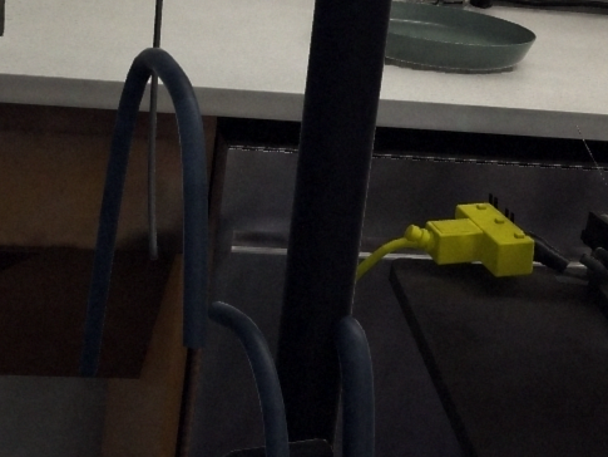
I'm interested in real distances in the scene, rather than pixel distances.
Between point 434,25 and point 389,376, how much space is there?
50.2cm

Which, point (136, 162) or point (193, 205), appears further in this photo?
point (136, 162)

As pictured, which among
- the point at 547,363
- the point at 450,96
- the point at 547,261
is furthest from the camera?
the point at 450,96

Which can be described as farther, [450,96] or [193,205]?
[450,96]

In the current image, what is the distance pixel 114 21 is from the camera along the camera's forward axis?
1.423 m

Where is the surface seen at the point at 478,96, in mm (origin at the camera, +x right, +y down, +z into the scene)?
(188, -144, 1302)

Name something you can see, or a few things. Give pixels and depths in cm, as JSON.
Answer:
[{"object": "dark green plate", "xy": [446, 25], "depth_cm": 159.6}]

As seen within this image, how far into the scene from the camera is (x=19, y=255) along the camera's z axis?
123.4cm

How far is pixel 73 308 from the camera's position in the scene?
1.425 m

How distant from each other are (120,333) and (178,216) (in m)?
0.285

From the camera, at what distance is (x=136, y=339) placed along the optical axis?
1.509 m

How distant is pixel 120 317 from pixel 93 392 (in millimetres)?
596

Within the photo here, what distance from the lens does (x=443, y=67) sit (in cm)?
139.5

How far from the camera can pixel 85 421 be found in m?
2.028

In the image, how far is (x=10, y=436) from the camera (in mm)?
2007

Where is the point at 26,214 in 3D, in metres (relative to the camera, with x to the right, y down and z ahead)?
(-0.292, -0.015, 1.226)

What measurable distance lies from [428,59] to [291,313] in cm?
90.1

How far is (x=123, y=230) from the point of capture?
4.127 feet
